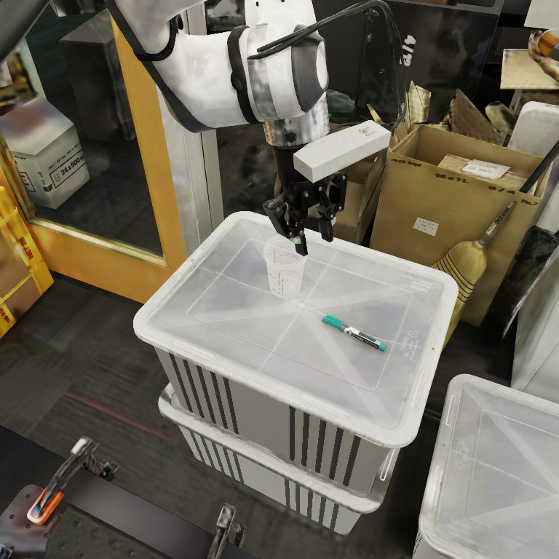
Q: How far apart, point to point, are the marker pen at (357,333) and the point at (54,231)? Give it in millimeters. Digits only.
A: 1275
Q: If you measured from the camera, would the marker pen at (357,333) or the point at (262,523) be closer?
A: marker pen at (357,333)
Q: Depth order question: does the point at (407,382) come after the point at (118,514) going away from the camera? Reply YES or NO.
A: YES.
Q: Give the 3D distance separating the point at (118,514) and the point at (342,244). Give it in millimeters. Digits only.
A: 737
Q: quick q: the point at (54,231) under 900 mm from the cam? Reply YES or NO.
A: NO.
